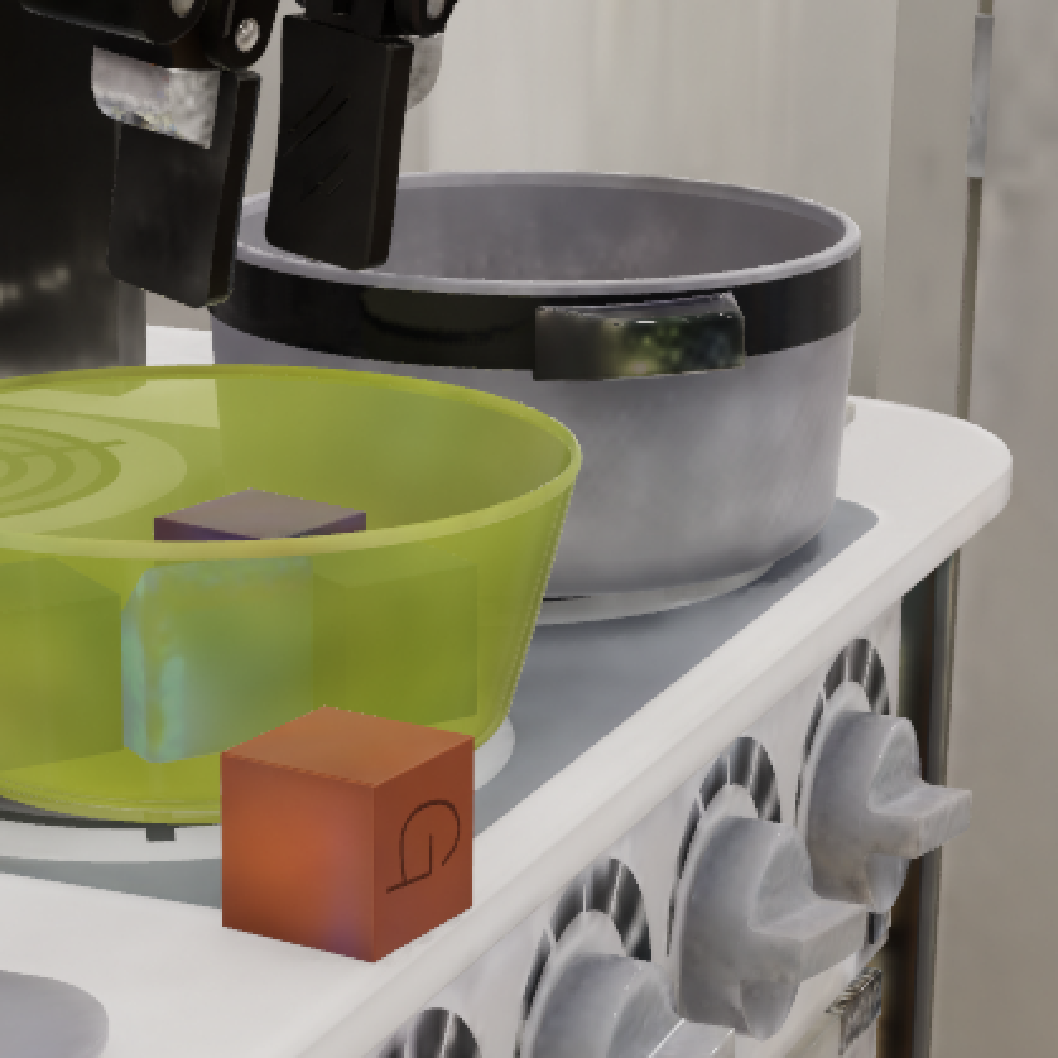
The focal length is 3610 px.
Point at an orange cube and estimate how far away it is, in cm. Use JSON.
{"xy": [377, 794], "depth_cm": 47.9}
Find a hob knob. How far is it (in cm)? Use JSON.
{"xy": [645, 1056], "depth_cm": 59.3}
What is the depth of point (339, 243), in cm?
59.2
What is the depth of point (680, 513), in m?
0.650
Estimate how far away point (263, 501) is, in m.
0.606
